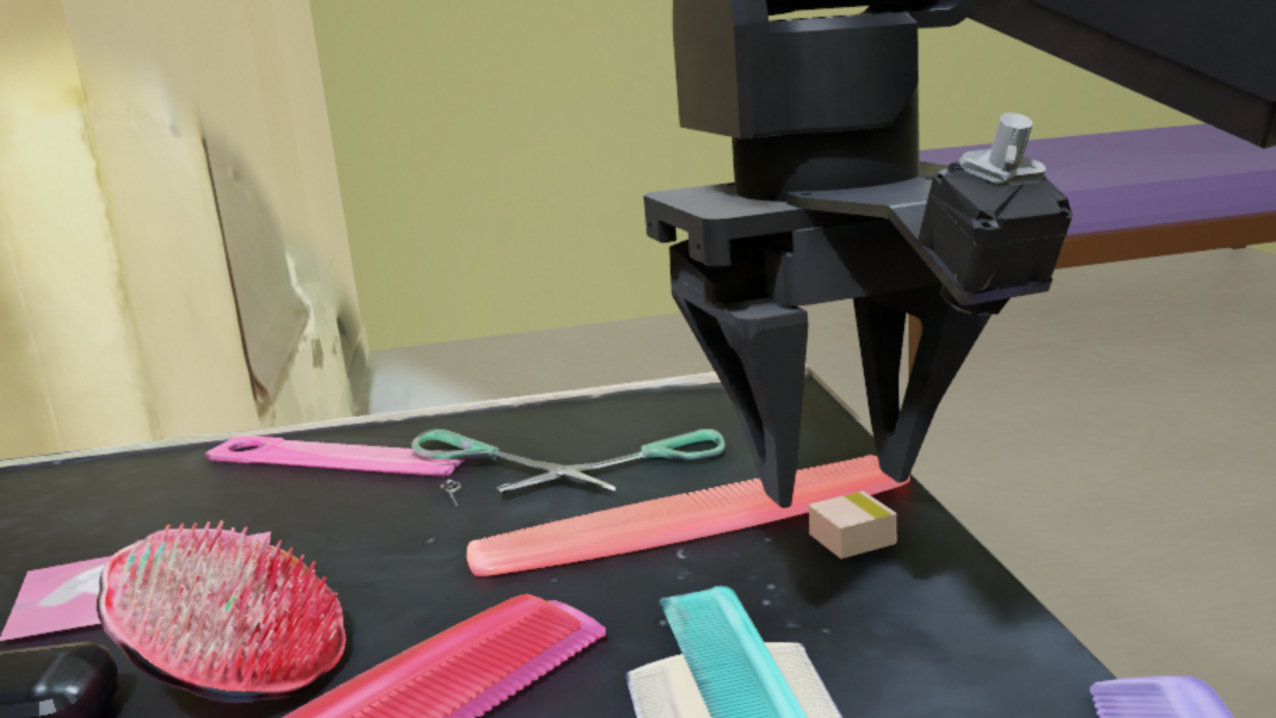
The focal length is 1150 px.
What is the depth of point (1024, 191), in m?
0.265
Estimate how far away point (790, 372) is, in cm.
33.7
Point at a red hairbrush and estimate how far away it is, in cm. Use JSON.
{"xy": [171, 581], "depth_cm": 39.8}
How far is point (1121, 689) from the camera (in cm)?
36.4
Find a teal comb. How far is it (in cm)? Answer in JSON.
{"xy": [728, 652], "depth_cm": 39.2}
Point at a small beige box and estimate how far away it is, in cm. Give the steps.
Pixel: (868, 522)
Edges: (810, 535), (895, 513)
Apparent size = √((895 - 810)² + (535 - 513)²) = 88 px
Actual size ≈ 3.8 cm
Distance from the camera = focal length · actual size / apparent size = 1150 · 3.8 / 88 = 49.7 cm
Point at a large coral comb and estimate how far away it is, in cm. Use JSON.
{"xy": [820, 484], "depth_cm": 52.7}
